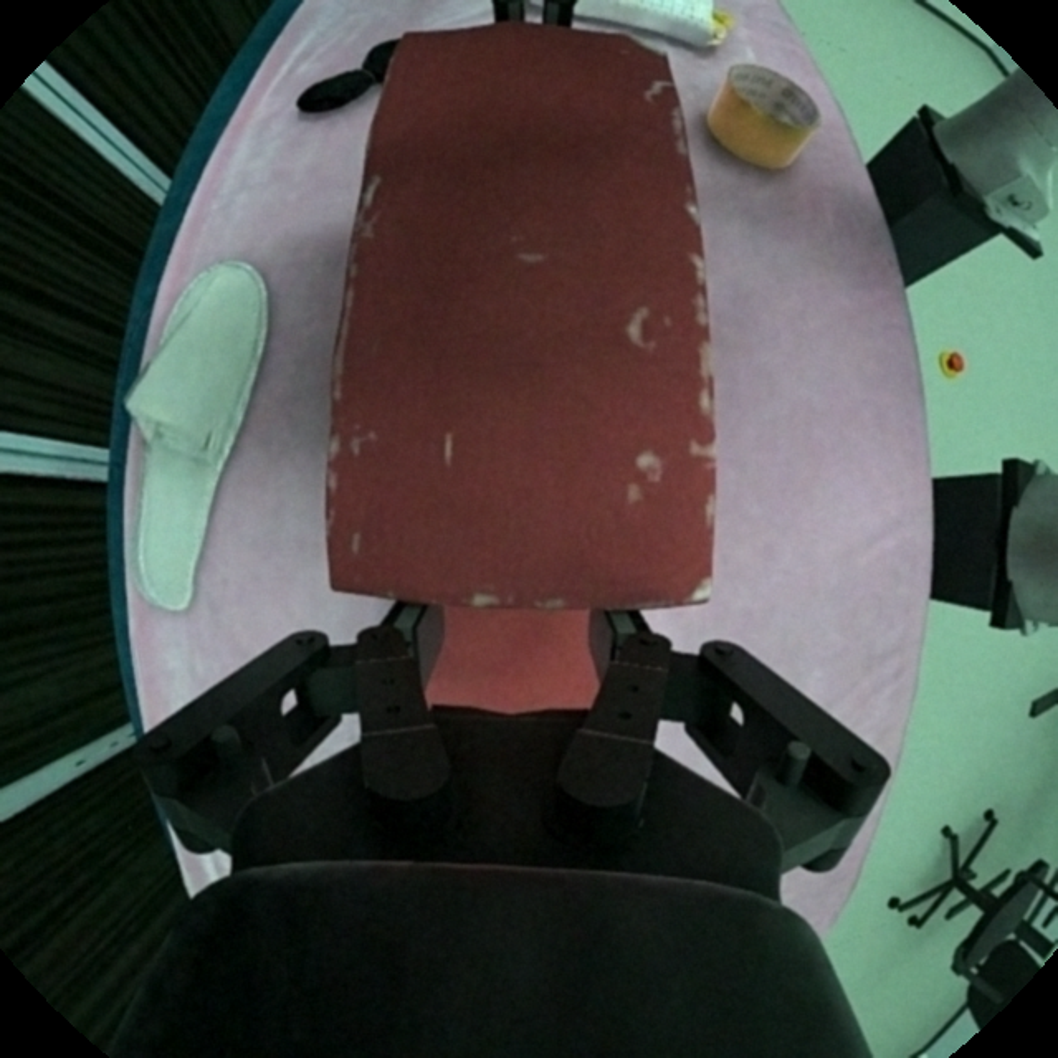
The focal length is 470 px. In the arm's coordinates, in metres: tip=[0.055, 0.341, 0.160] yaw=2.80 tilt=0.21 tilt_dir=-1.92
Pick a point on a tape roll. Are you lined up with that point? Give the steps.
Tape roll: at (754, 123)
Where the gripper would land: (519, 581)
Gap right in the image ≈ 0.176 m
Gap up in the image ≈ 0.352 m
Image right, in the arm's axes = (cos(yaw), sin(yaw)) = (cos(2.80), sin(2.80)) = (-0.942, 0.335)
Image up, in the arm's axes = (-sin(yaw), cos(yaw)) = (-0.335, -0.942)
Move = gap right × image right + gap up × image up = 0.176 × (-0.942, 0.335) + 0.352 × (-0.335, -0.942) = (-0.284, -0.273) m
New position = tip + move = (0.055, 0.341) + (-0.284, -0.273) = (-0.229, 0.068) m
Length of the move = √((-0.284)² + (-0.273)²) = 0.394 m
Lined up (within 0.02 m)? 0.394 ≥ 0.02, so no
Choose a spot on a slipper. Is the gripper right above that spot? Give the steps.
Slipper: at (214, 323)
Where the gripper would land: (519, 581)
Gap right in the image ≈ -0.229 m
Gap up in the image ≈ 0.172 m
Image right, in the arm's axes = (cos(yaw), sin(yaw)) = (cos(2.80), sin(2.80)) = (-0.942, 0.335)
Image up, in the arm's axes = (-sin(yaw), cos(yaw)) = (-0.335, -0.942)
Move = gap right × image right + gap up × image up = -0.229 × (-0.942, 0.335) + 0.172 × (-0.335, -0.942) = (0.158, -0.239) m
New position = tip + move = (0.055, 0.341) + (0.158, -0.239) = (0.213, 0.102) m
Length of the move = √(0.158² + (-0.239)²) = 0.287 m
Lined up (within 0.02 m)? 0.287 ≥ 0.02, so no
